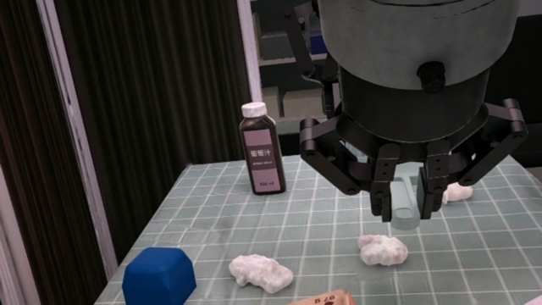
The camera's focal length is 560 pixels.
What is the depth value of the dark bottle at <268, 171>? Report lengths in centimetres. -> 94.6
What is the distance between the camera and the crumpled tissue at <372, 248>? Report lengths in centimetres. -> 69.8
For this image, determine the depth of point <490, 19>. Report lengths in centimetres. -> 21.6
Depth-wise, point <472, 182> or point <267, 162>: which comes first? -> point <472, 182>
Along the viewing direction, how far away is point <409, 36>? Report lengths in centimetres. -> 21.6
